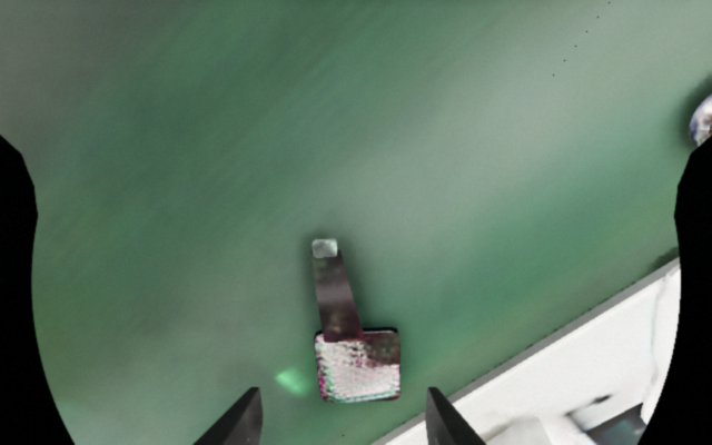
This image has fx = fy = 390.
Operator: From the spot at pixel (625, 197), how far is the spot at pixel (334, 162) in m? Return JSON.
Robot: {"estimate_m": 0.098}
Operator: From the viewpoint of this shot, is the spot at pixel (536, 294) under 0.35 m away? Return JSON.
Robot: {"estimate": true}
Operator: Now find how far the spot at pixel (364, 28) is from the spot at pixel (369, 334). (Unit: m) Return JSON.
Robot: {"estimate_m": 0.104}
Operator: Between the spot at pixel (364, 28) and the spot at pixel (593, 342), which is nearer the lens? Return JSON.
Robot: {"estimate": "spot at pixel (364, 28)"}
Operator: camera to the spot at pixel (334, 162) distance pls
(Unit: m) Return JSON.
Robot: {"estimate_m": 0.127}
Operator: At what distance from the camera does the spot at pixel (625, 197) appear in m? Return JSON.
Robot: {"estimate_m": 0.130}
